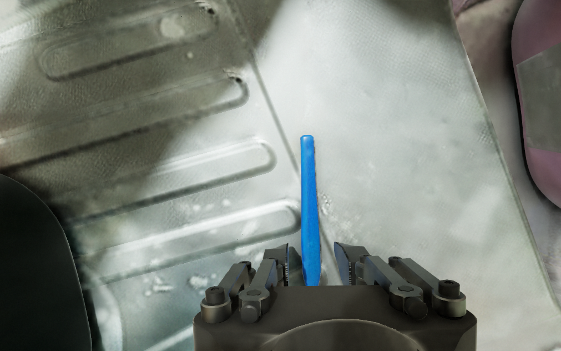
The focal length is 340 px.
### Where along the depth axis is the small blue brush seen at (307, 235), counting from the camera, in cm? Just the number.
23.3

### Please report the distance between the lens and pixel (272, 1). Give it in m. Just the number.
0.230

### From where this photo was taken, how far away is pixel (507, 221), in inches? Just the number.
9.4

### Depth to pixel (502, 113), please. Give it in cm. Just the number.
34.7

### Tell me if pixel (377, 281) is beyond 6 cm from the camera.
yes

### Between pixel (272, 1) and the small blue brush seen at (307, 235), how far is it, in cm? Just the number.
15.9

